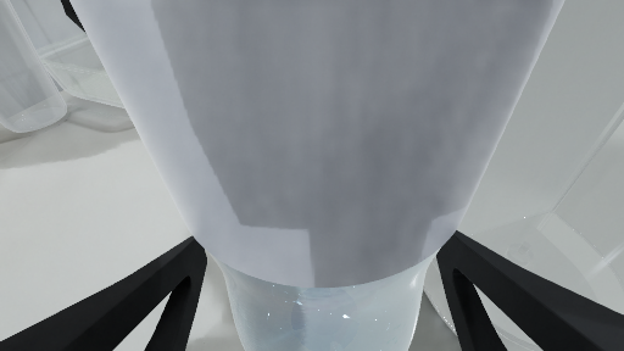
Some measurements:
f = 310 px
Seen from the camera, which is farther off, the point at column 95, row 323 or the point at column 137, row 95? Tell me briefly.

Probably the point at column 95, row 323.

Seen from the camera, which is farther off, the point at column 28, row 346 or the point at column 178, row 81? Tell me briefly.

Probably the point at column 28, row 346.

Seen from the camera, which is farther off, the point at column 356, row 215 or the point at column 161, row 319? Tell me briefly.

Probably the point at column 161, row 319.

